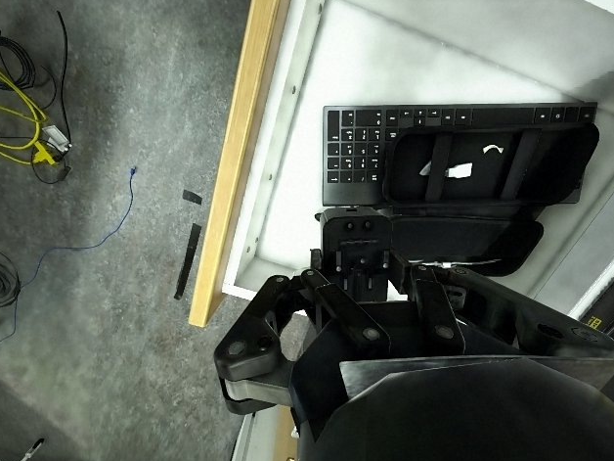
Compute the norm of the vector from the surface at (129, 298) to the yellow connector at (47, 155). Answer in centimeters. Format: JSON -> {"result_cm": 82.3}
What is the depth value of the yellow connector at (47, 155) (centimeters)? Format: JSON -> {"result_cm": 95.3}
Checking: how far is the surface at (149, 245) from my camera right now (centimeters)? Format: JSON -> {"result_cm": 109.2}
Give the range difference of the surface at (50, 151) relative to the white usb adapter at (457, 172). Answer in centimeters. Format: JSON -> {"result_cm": 70.6}
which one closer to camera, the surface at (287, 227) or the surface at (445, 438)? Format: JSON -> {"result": "surface at (445, 438)"}
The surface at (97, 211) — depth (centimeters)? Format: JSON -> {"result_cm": 104.7}
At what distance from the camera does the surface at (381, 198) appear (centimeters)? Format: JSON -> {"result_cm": 28.1}
